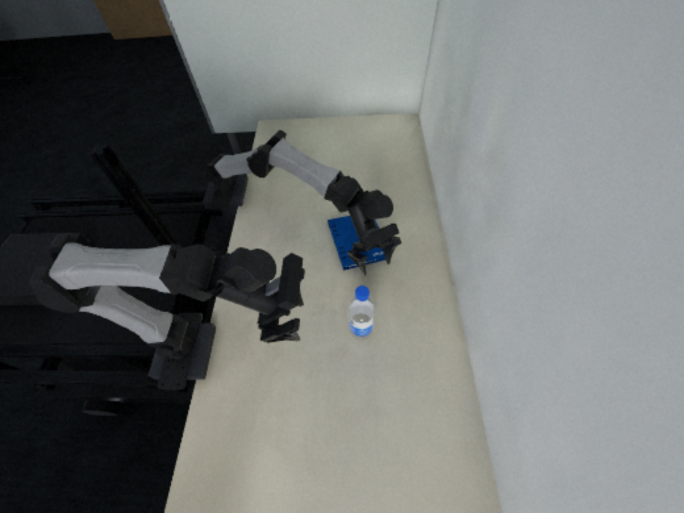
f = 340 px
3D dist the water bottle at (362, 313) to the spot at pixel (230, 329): 40 cm
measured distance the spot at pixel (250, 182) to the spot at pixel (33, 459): 153 cm
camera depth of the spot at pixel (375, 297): 100 cm
